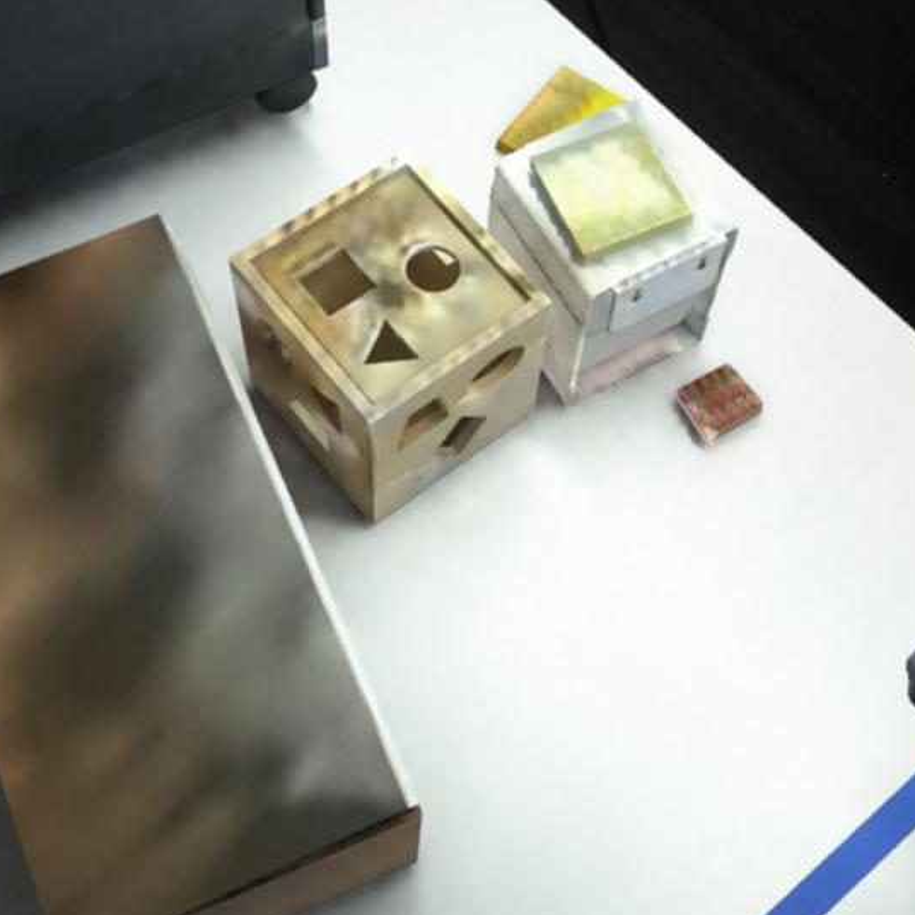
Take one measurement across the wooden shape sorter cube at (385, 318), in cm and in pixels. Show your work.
Physical size ≈ 19.6 cm
Edges: (308, 209), (479, 451)
Size in the image = √((479 − 308)² + (451 − 209)²) = 296 px
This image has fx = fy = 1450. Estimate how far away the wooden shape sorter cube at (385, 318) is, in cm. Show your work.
Distance from the camera = focal length × physical size ÷ size in the image = 1450 × 19.6 ÷ 296 = 96.0 cm
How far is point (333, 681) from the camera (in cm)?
77.1
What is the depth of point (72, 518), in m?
0.810
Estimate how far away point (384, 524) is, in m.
0.969
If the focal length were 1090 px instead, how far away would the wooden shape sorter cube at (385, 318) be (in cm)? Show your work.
Distance from the camera = focal length × physical size ÷ size in the image = 1090 × 19.6 ÷ 296 = 72.2 cm
